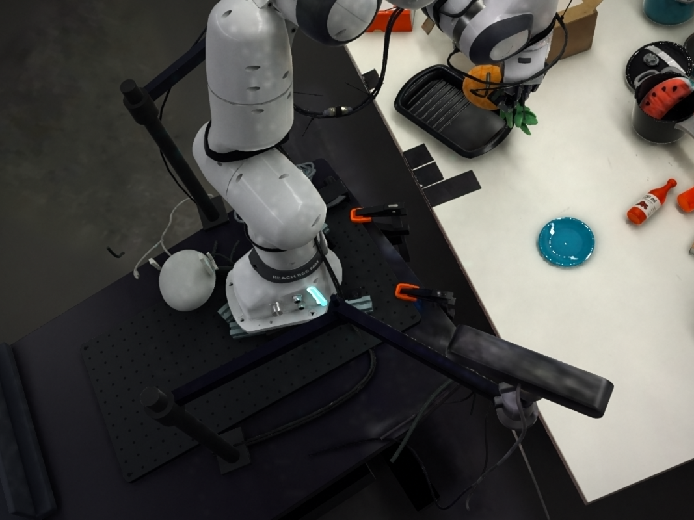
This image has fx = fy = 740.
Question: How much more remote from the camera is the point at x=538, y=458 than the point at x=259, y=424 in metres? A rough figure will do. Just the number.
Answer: 0.6

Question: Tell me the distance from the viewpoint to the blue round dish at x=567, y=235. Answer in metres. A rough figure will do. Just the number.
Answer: 1.4

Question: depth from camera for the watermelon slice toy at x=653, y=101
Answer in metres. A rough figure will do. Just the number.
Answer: 1.4

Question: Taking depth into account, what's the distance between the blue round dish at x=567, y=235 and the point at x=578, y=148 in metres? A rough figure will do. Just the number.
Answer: 0.2

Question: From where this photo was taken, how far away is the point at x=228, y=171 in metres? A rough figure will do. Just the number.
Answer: 1.1

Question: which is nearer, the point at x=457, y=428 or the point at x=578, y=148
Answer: point at x=578, y=148

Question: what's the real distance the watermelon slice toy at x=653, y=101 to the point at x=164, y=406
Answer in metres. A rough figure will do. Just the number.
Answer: 1.1

